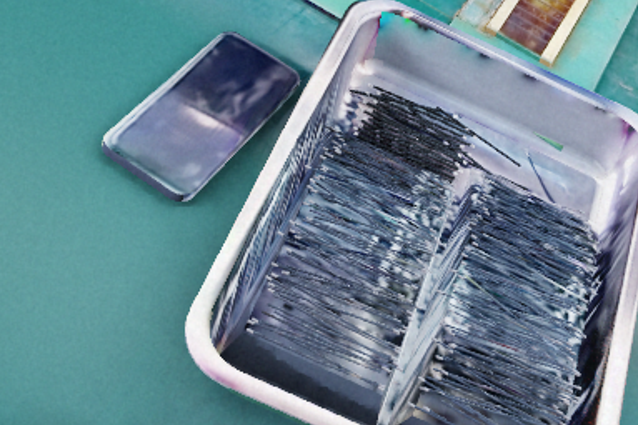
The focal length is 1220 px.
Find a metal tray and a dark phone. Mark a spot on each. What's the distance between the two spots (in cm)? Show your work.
Metal tray: pixel (455, 65), depth: about 95.1 cm
Dark phone: pixel (205, 95), depth: about 87.0 cm
Gap in the image plane: about 18.5 cm
Depth gap = 95.1 - 87.0 = 8.1 cm
Straight-line distance = sqrt(gap in the image plane^2 + depth gap^2) = sqrt(18.5^2 + 8.1^2) = 20.2 cm
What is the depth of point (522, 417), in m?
0.732
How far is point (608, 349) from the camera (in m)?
0.785
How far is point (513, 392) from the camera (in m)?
0.745
